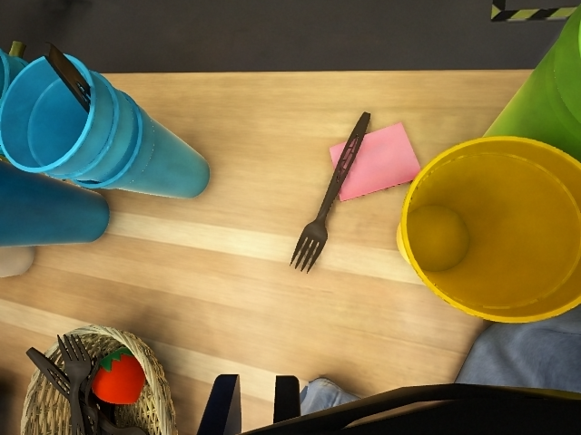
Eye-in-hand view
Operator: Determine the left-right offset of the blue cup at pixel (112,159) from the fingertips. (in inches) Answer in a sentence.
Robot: The lateral shift required before the jaws line up with the blue cup at pixel (112,159) is 4.3 inches left.
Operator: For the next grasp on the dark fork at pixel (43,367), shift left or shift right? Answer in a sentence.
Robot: From the hand's current position, the dark fork at pixel (43,367) is to the left.
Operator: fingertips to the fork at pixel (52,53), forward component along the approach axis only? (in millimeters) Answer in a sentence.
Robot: To be level with the fork at pixel (52,53), the gripper must still advance 72 millimeters.
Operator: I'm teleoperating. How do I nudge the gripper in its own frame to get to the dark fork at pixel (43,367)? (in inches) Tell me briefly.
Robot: It's 8.8 inches left, 4.9 inches down and 6.3 inches forward.
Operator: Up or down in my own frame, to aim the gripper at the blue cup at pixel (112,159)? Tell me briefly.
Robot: Move the gripper up.
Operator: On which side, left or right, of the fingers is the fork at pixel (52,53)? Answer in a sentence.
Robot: With respect to the fingers, the fork at pixel (52,53) is located on the left.
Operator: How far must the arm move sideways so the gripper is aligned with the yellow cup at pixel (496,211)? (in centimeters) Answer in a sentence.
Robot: In the left-right direction, the yellow cup at pixel (496,211) is displaced from the claw by 15.1 centimeters right.
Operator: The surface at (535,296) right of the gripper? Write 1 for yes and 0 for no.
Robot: 1
